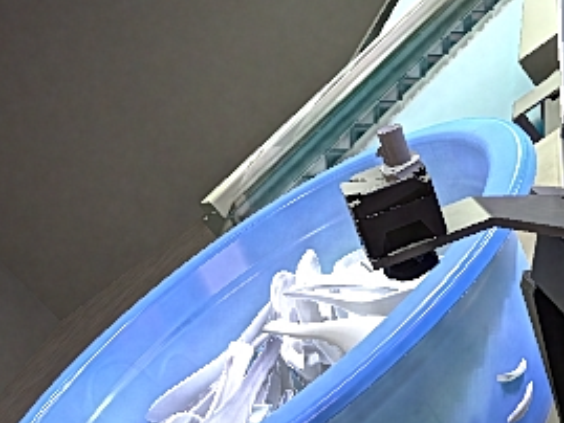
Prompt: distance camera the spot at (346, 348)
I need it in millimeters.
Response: Approx. 433mm.

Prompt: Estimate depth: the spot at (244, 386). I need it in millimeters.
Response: Approx. 539mm.

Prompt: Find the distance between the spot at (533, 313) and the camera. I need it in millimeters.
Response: Approx. 347mm.

